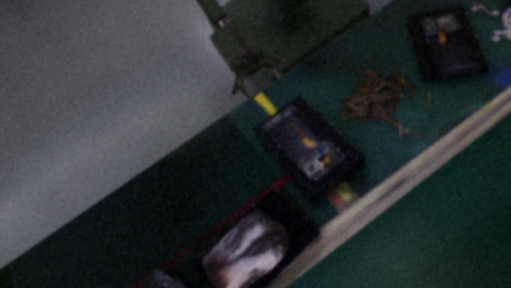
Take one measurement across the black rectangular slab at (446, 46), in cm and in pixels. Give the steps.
Actual size ≈ 8.0 cm
Opposite edges: (430, 52), (467, 39)
Apparent size = √((467 − 430)² + (52 − 39)²) = 39 px
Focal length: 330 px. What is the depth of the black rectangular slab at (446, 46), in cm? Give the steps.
Distance from the camera = focal length × actual size / apparent size = 330 × 8.0 / 39 = 67.7 cm
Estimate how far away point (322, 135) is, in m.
0.604
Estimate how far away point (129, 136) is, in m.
1.802
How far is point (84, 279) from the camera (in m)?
0.619
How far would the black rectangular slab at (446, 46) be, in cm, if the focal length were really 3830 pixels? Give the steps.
Distance from the camera = focal length × actual size / apparent size = 3830 × 8.0 / 39 = 785.6 cm
